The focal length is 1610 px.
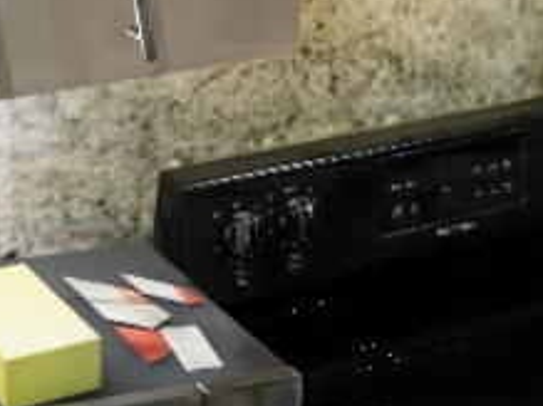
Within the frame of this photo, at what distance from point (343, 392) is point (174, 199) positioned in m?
0.34

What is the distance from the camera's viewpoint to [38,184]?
5.892 ft

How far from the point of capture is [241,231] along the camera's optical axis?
182.2cm

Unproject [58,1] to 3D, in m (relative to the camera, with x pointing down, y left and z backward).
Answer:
(-0.167, 0.176, -1.343)

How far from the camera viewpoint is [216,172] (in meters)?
1.83

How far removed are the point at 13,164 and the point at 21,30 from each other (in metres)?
0.45

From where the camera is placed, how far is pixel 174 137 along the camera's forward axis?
6.123ft

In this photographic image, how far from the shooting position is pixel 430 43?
2013 millimetres

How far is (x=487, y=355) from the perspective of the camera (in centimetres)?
205.9

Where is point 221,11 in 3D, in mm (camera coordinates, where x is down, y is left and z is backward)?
(-170, 44, -1432)

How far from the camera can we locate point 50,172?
5.899ft

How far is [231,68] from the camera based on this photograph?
1870 mm

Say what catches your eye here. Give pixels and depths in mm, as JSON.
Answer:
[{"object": "yellow box", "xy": [13, 330], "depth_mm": 1487}]
